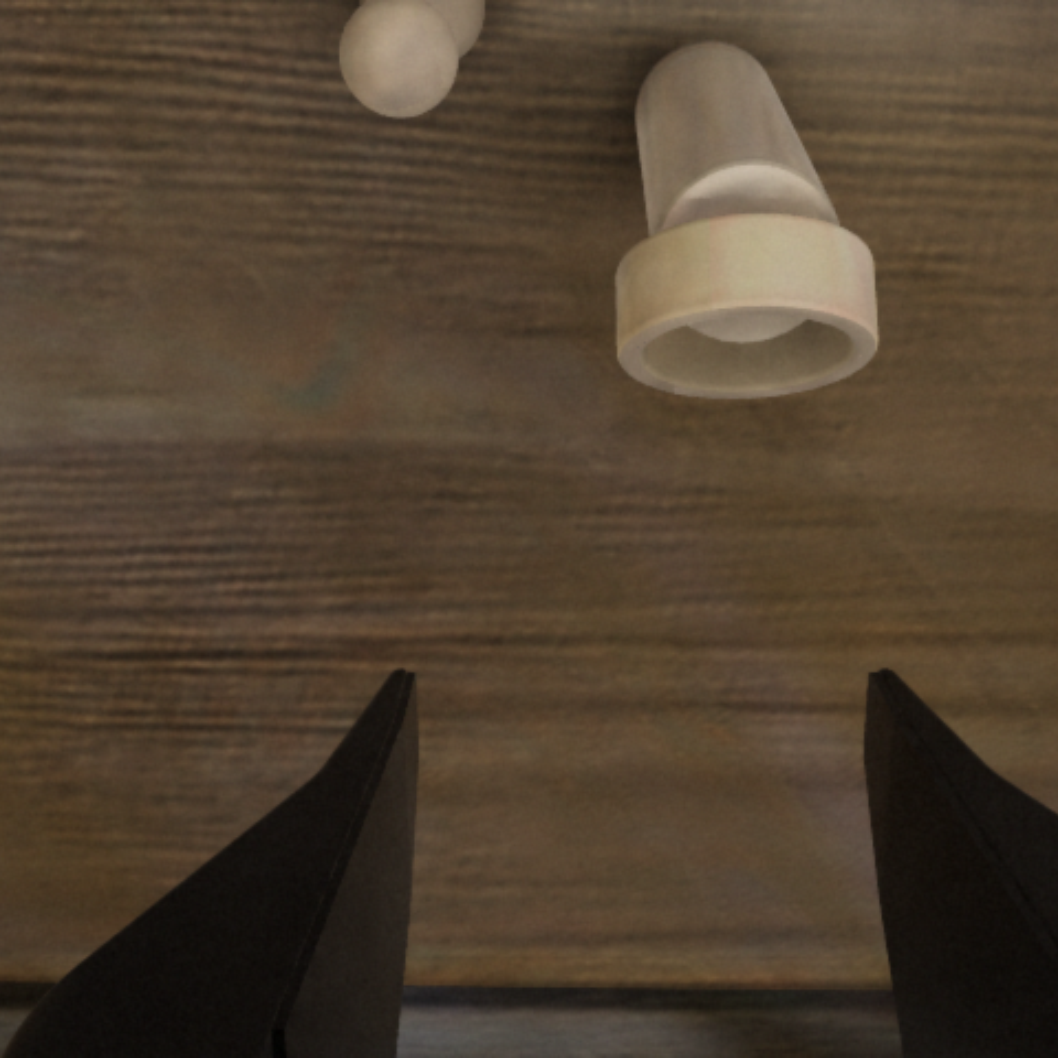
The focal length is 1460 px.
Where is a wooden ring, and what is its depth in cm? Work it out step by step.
Location: (805, 258)
Edges: (617, 309), (874, 301)
Size in pixels = sqrt((874 - 617)**2 + (309 - 301)**2) = 257 px
Physical size ~ 3.8 cm
Depth = focal length * physical size / size in pixels = 1460 * 3.8 / 257 = 21.6 cm
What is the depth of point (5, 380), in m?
0.330
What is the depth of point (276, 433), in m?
0.337
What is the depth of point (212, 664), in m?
0.368
